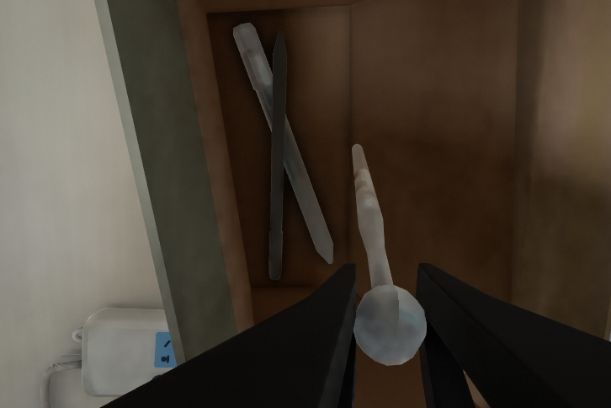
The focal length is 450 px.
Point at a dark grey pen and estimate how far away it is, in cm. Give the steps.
Position in the image: (278, 84)
Endpoints: (275, 279), (280, 30)
Apparent size = sqrt((280 - 275)^2 + (279 - 30)^2) = 249 px
Physical size ≈ 19.8 cm
Depth = focal length * physical size / apparent size = 450 * 19.8 / 249 = 35.8 cm
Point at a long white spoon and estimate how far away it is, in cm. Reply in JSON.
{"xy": [397, 317], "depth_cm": 9.2}
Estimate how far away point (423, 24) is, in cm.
22.1
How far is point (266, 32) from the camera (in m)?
0.339
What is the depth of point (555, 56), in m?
0.126
